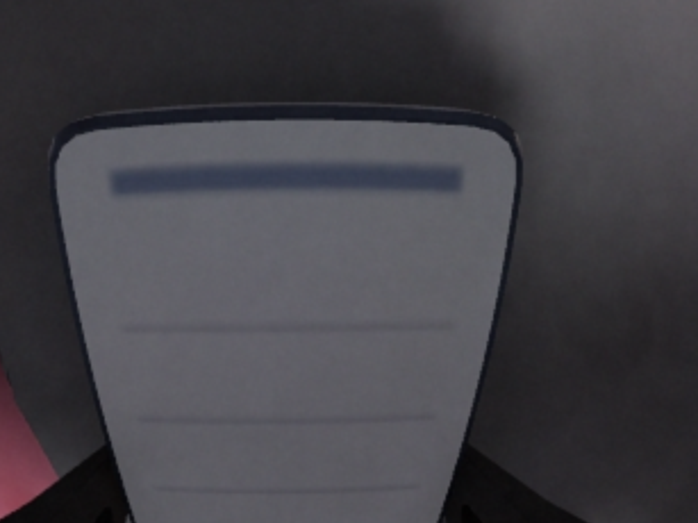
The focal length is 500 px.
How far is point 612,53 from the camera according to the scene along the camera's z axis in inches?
4.15

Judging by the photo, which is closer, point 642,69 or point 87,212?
point 87,212

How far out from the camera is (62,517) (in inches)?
2.57

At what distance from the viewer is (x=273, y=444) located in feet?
0.298

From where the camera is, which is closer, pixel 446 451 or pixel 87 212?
pixel 87 212

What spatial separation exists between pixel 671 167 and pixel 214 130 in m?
0.118

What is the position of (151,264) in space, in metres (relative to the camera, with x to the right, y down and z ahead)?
(-0.031, 0.000, 0.074)

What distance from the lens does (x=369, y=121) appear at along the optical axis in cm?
7.0

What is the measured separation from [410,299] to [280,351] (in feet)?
0.076

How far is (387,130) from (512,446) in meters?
0.117

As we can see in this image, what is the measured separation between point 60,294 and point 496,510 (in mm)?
112

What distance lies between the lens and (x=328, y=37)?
0.099 m

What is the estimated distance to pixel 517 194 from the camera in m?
0.077

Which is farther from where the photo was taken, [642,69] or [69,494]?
[642,69]

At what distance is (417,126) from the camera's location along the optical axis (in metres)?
0.071

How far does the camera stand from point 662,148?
115 millimetres

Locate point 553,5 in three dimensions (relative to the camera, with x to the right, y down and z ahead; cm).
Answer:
(4.9, -5.9, 10.0)
